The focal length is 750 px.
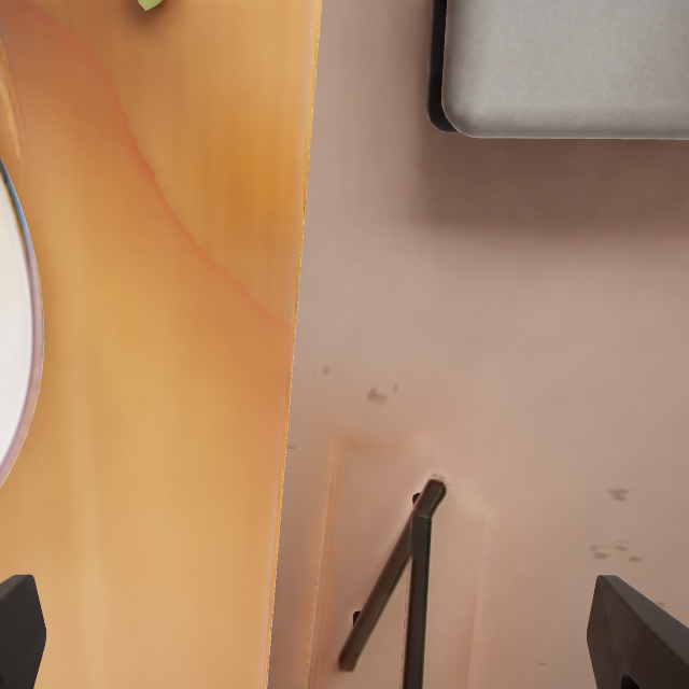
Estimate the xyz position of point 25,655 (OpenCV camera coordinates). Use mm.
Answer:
(-49, 48, 116)

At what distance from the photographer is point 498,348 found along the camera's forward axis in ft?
3.46

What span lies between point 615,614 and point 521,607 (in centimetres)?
124.7

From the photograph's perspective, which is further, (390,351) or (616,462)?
(616,462)

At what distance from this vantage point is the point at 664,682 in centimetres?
9.5

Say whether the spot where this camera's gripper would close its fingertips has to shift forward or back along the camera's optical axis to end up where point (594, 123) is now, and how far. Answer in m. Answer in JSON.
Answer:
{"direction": "forward", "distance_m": 0.621}

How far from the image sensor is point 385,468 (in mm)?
1140

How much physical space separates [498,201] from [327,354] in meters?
0.31

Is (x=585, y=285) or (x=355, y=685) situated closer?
(x=585, y=285)

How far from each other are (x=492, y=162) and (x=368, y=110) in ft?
0.55

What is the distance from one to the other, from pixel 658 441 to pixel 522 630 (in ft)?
1.36

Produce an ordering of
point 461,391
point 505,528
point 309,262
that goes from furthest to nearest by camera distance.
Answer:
point 505,528 → point 461,391 → point 309,262

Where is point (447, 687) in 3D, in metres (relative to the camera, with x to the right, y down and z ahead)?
(0.184, 0.612, 1.344)

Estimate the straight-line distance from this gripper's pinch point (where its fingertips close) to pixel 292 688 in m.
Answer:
1.35

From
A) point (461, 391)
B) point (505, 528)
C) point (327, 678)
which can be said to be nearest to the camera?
point (461, 391)

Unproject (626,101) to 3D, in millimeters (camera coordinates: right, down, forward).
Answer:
(273, -235, 730)

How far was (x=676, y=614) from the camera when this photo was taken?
127.2cm

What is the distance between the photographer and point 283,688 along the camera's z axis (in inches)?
52.88

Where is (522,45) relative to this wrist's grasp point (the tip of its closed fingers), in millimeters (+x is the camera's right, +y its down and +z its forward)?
(172, -323, 586)

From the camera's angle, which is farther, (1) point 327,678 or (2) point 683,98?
(1) point 327,678

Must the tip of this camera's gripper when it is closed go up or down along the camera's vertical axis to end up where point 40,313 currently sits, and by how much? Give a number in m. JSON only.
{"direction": "up", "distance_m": 0.049}

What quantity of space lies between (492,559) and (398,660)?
26.9cm

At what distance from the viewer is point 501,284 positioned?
1.01 metres

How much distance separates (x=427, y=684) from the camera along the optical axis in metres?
1.34

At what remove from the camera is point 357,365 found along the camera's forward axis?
1.06 m

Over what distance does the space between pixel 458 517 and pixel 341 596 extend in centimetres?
24.6

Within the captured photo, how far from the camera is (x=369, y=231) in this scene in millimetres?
980
